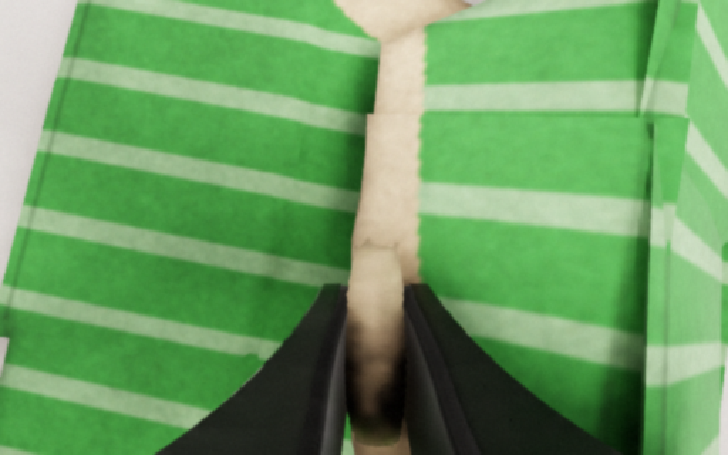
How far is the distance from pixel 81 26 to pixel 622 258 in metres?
0.175

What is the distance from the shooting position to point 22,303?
0.138 meters

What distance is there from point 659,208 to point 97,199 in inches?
6.10

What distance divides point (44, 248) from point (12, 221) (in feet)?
0.079

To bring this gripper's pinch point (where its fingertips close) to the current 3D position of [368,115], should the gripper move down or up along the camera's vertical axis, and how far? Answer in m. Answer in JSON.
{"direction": "up", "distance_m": 0.052}

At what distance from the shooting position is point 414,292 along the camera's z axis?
9.2cm

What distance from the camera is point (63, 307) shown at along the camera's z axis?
0.451 ft

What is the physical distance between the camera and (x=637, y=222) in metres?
0.084

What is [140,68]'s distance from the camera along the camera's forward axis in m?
0.143

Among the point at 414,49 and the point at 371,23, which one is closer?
the point at 414,49

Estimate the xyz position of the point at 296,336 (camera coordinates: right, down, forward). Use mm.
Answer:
(-12, 19, 75)

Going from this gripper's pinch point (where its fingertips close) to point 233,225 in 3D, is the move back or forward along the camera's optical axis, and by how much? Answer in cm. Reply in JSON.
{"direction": "forward", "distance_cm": 3.6}

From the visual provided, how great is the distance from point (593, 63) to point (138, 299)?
14.3 centimetres

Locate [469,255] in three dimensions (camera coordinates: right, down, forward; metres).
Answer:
(0.024, 0.006, 0.097)

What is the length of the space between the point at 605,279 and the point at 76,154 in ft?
0.516

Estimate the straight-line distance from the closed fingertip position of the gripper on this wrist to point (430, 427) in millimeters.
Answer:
38

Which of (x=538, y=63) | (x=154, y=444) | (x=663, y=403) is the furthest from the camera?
(x=154, y=444)

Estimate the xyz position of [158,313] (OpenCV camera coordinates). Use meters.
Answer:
(-0.065, 0.027, 0.137)

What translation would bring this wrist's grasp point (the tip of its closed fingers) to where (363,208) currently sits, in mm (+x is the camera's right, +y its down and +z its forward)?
(-3, -27, 5)

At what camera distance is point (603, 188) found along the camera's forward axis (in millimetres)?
87

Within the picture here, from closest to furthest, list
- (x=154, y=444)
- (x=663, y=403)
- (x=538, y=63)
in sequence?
(x=663, y=403)
(x=538, y=63)
(x=154, y=444)

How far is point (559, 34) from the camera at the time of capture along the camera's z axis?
0.101m

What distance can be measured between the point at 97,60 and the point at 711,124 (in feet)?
0.611

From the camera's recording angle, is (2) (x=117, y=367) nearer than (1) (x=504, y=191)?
No

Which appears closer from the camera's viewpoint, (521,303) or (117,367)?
(521,303)

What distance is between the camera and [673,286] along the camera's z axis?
8.5 cm

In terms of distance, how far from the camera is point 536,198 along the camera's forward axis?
0.303ft
